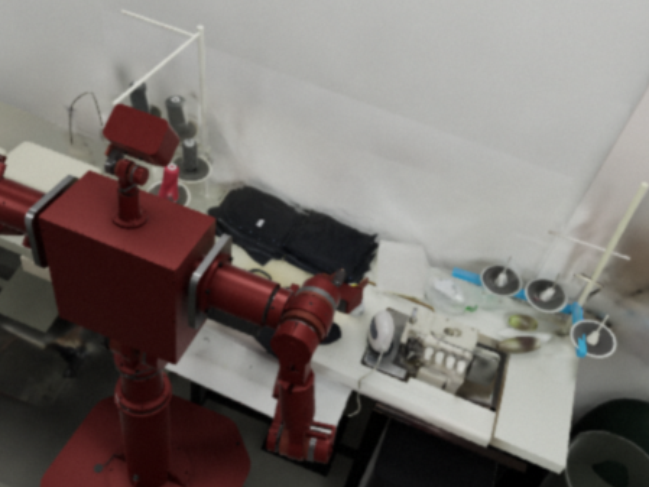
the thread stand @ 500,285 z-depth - 6.2 ft
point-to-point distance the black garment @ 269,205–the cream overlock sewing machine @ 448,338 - 2.4 ft
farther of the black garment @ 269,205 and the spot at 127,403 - The black garment @ 269,205
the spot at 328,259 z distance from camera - 6.4 ft
